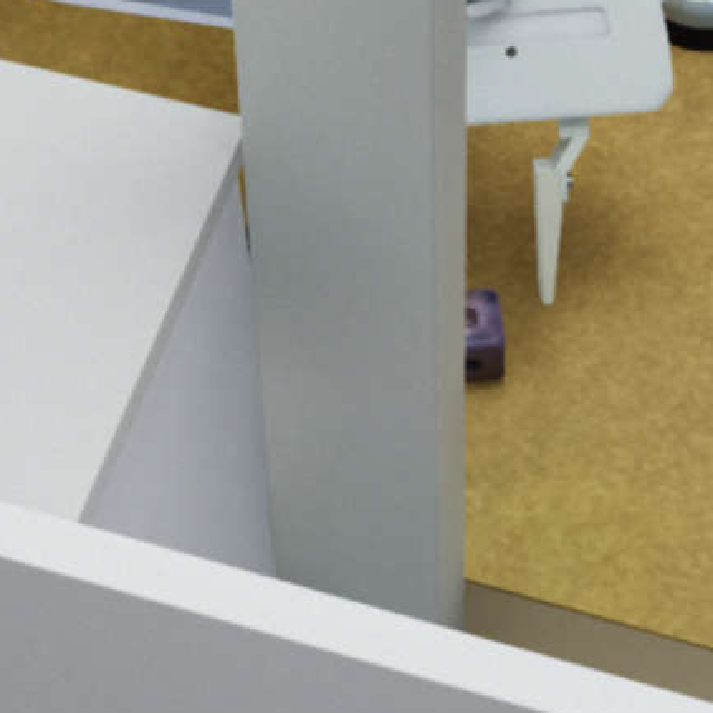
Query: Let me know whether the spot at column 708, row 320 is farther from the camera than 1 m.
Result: Yes
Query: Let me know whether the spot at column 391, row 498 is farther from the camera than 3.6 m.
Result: No
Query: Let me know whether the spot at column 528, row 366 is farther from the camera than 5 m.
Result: No
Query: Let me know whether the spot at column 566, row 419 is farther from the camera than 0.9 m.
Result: Yes
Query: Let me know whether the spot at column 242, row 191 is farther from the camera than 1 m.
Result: Yes
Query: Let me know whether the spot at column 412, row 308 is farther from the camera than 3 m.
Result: No
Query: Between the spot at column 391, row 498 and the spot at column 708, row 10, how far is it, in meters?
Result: 0.44
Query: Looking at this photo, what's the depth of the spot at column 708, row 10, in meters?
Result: 2.09
